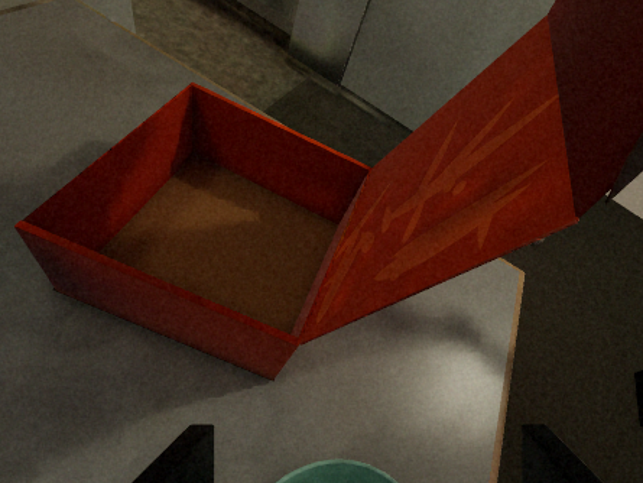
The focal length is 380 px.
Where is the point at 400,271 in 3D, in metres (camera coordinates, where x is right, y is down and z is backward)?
(0.045, 0.017, -0.206)

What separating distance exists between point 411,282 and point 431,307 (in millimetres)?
276

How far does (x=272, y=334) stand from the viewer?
271 millimetres

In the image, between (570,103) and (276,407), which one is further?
(276,407)

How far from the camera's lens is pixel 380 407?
1.186 feet

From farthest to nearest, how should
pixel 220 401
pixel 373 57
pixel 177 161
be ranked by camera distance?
pixel 373 57, pixel 177 161, pixel 220 401

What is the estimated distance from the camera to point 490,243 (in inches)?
5.98

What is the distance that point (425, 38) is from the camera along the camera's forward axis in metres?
1.632

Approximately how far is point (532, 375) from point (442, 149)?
140.6cm

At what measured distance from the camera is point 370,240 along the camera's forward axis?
0.897 feet

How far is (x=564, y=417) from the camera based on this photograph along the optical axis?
4.147ft

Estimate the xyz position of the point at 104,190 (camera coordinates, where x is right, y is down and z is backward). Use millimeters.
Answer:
(-177, -42, -341)

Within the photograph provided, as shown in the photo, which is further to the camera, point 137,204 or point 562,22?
point 137,204

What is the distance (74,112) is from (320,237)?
0.303 meters

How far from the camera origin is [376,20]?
1693 mm

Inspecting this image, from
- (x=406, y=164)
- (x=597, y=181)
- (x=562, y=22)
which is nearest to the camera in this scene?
(x=597, y=181)

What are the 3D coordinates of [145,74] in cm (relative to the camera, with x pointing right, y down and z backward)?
(-22.3, -21.5, -52.6)

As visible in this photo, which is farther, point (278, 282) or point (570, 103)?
point (278, 282)

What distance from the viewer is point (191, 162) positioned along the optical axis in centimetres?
46.1

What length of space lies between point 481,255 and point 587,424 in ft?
5.245

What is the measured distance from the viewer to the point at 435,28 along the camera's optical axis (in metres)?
1.586

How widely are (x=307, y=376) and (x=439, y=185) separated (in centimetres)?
22.7

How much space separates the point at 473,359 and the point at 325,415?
18.9cm
